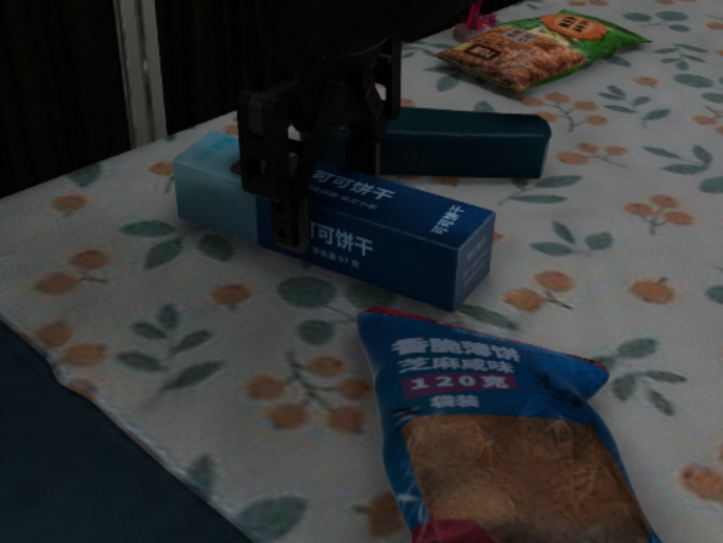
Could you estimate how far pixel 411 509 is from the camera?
0.371 meters

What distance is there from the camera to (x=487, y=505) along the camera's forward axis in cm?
36.6

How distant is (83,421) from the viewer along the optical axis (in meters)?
0.454

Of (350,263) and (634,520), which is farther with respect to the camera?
(350,263)

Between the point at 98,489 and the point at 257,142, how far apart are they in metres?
0.191

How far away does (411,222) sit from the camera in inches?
20.83

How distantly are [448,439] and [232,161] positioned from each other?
27.0cm

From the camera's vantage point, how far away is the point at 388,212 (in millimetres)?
538

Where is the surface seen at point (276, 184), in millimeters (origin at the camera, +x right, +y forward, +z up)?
(-46, 492, 47)

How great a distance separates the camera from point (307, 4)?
1.533ft

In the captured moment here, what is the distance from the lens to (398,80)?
58.1cm

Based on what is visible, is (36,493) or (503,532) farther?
(36,493)

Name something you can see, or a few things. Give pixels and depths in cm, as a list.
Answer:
- dark teal container [465, 142]: 65.3 cm
- blue snack bag [475, 447]: 38.8 cm

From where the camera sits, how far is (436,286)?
0.526 m

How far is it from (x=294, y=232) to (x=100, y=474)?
17.7cm

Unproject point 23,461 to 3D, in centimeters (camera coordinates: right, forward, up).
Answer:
(-15.8, 43.1, -8.9)

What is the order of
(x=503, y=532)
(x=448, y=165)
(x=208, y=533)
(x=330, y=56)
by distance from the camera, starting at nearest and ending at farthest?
1. (x=503, y=532)
2. (x=208, y=533)
3. (x=330, y=56)
4. (x=448, y=165)

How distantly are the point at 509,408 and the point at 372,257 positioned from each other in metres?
0.162
